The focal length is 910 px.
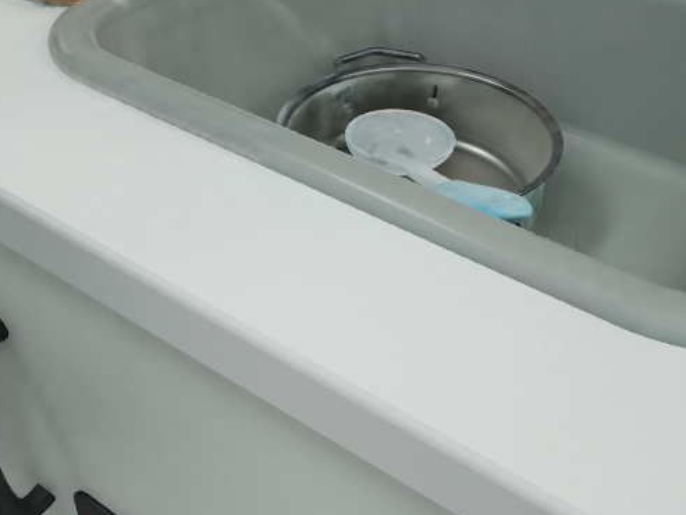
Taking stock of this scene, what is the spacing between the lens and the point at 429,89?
35.3 centimetres

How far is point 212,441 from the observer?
23.6 centimetres

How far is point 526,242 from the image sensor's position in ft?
0.650

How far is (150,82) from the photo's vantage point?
0.826 feet

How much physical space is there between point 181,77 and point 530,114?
12.5 centimetres

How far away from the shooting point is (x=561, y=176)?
347mm

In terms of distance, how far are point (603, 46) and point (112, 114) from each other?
19.0 cm

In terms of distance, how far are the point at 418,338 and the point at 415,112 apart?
7.21 inches

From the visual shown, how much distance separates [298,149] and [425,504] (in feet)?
0.297

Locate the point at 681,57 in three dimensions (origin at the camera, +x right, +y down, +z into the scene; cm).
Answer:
(12.2, -7.2, 32.5)

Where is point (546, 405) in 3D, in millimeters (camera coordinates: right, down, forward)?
(38, 28, 168)

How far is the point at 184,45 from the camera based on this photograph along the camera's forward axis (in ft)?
1.047

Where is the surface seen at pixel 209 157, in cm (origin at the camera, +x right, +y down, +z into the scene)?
(-3.4, -2.5, 23.3)

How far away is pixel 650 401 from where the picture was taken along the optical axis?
169 mm

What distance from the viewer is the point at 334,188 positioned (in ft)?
0.718

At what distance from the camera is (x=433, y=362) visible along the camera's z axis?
0.177 meters

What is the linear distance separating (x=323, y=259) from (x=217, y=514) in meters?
0.094
